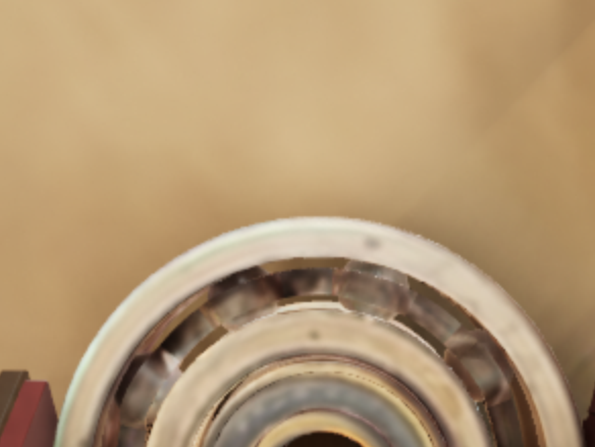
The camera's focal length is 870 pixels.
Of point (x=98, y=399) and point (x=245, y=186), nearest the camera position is point (x=98, y=399).
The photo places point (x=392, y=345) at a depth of 117 mm.
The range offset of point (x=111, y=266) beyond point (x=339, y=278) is 30 mm.
